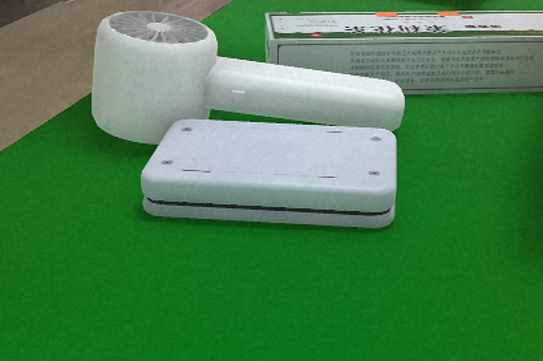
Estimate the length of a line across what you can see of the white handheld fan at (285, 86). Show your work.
Real size: about 15.2 cm
Edges: (93, 73), (403, 94)
Size in the image = sqrt((403 - 93)^2 + (94 - 73)^2) = 311 px
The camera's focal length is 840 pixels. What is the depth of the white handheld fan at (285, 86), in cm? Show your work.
Distance = focal length * real size / size in the image = 840 * 15.2 / 311 = 41.1 cm
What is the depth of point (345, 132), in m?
0.39
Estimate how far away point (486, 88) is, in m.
0.50
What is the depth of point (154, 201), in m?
0.35
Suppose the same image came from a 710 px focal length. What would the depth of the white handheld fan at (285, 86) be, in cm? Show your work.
Distance = focal length * real size / size in the image = 710 * 15.2 / 311 = 34.7 cm
